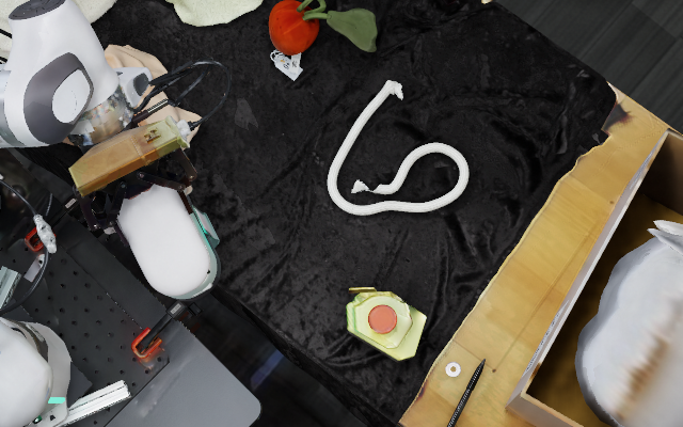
[request] At what distance from the camera does the red plush vegetable located at (289, 16) appear (m)? Roughly is fine. Answer in a sentence.
[reply] The red plush vegetable located at (289, 16) has a depth from the camera of 2.2 metres.
[request] What's the distance from my viewpoint to the white rope located at (337, 200) (m)? Roughly is fine. Answer in a sentence.
[reply] Relative to the camera, the white rope located at (337, 200) sits at a depth of 2.2 metres.
[request] Camera-to-emergency stop button located at (388, 319) range (m)? Roughly is fine. Answer in a sentence.
[reply] From where the picture was taken, the emergency stop button located at (388, 319) is about 2.0 metres away.
